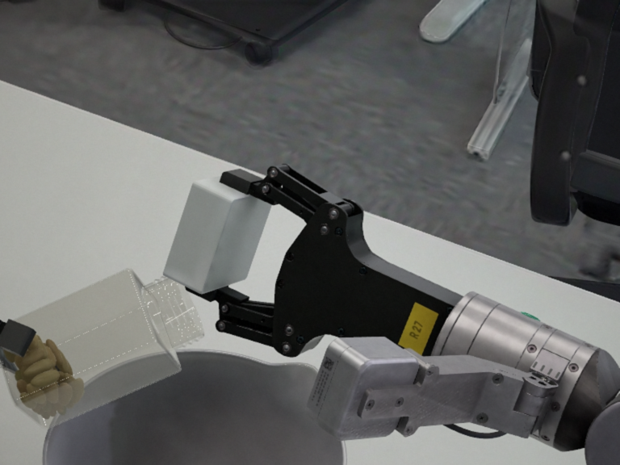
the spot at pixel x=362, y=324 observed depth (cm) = 83.6
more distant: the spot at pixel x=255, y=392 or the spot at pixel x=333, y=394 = spot at pixel x=255, y=392
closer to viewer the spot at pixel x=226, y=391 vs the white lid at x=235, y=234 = white lid at x=235, y=234
